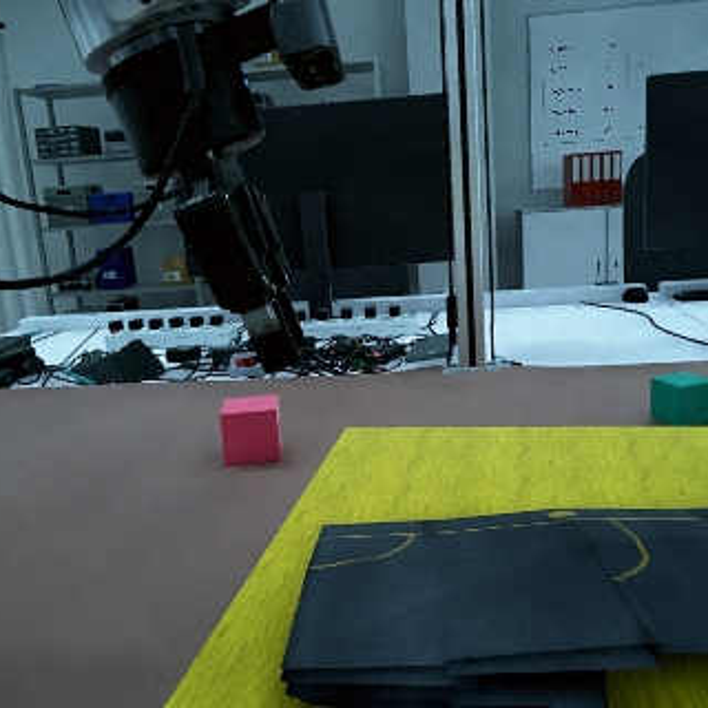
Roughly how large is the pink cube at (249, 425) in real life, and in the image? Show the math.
True size ~ 7.8 cm
Edges: (247, 397), (253, 464)
Size in pixels = sqrt((253 - 247)**2 + (464 - 397)**2) = 67 px
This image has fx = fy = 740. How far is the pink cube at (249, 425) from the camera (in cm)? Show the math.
Distance from the camera = focal length * true size / size in pixels = 740 * 7.8 / 67 = 86.1 cm
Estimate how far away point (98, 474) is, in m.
0.830
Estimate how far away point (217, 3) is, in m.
0.386
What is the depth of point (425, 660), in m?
0.292
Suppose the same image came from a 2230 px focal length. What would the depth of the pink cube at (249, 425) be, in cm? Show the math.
Distance from the camera = focal length * true size / size in pixels = 2230 * 7.8 / 67 = 259.6 cm
